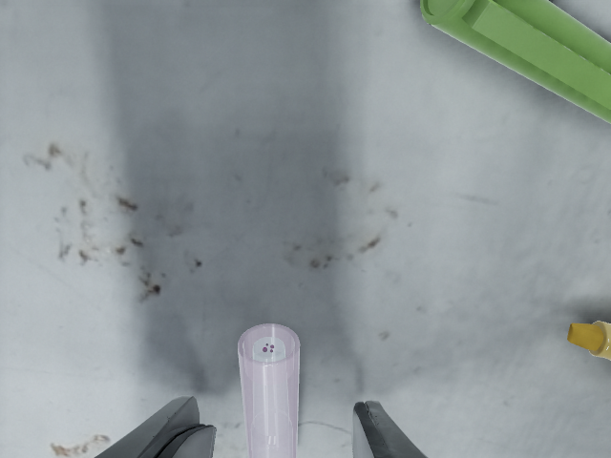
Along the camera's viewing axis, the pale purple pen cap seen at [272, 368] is 133 millimeters out.
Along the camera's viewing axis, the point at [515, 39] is 99 millimeters out.
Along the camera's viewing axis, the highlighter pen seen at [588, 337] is 135 millimeters out.
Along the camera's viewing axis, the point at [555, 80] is 107 millimeters out.
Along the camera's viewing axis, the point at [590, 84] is 104 millimeters out.
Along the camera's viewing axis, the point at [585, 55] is 104 millimeters out.
